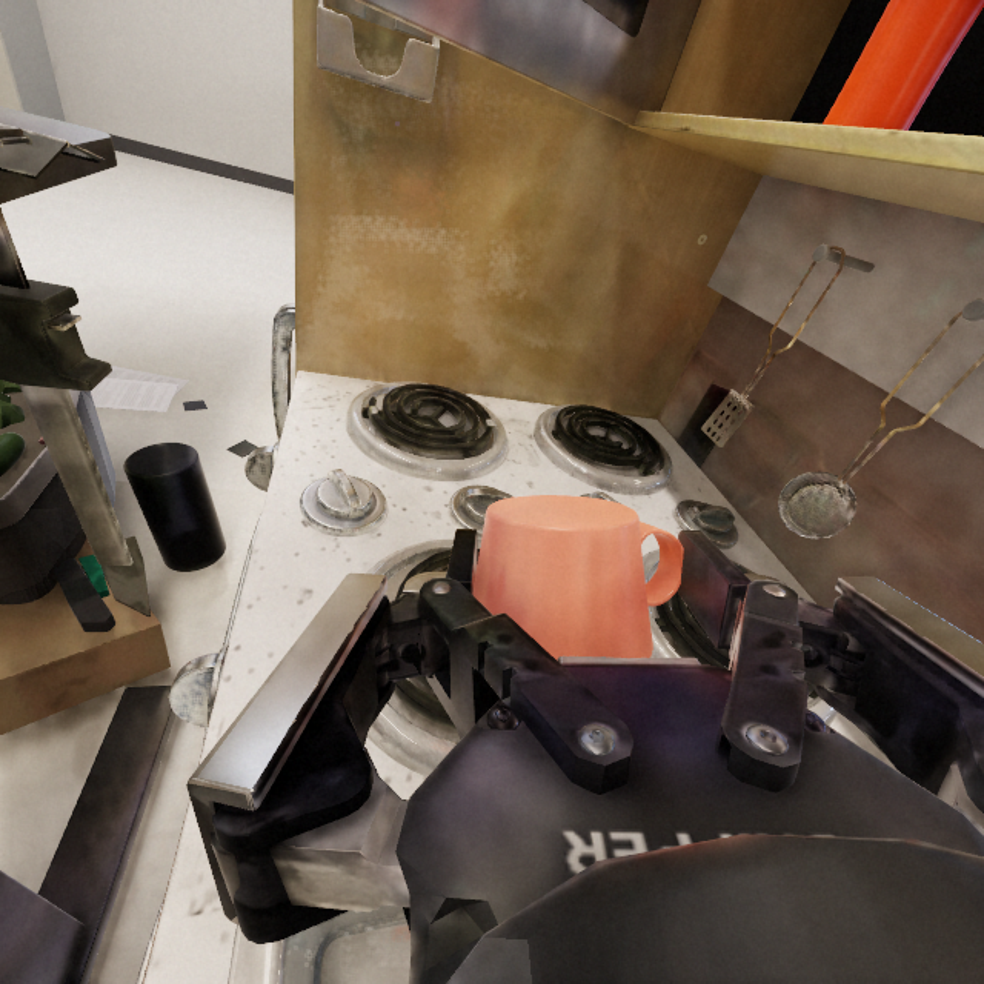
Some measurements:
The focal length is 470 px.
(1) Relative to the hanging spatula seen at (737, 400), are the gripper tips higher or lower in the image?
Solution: In the image, the gripper tips appear lower than the hanging spatula seen at (737, 400).
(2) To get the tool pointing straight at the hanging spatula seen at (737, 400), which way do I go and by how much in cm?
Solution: Roughly 15.5 centimeters to the right and 1.8 centimeters up.
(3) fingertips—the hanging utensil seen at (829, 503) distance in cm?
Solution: About 21.4 centimeters.
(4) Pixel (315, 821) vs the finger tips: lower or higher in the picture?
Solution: In the picture, pixel (315, 821) appears lower than the finger tips.
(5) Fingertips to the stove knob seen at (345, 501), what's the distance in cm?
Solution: Looks like 16.4 centimeters.
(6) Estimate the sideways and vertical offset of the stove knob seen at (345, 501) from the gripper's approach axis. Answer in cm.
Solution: Aligning the claw with the stove knob seen at (345, 501) in the gripper's own frame takes 12.0 centimeters to the left and 2.8 centimeters down.
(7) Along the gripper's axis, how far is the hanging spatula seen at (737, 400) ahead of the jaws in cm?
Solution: The hanging spatula seen at (737, 400): 20.7 centimeters.
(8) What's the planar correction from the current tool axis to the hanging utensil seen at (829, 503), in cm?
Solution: Aligning the claw with the hanging utensil seen at (829, 503) in the gripper's frame takes 17.7 centimeters to the right and 3.1 centimeters down.
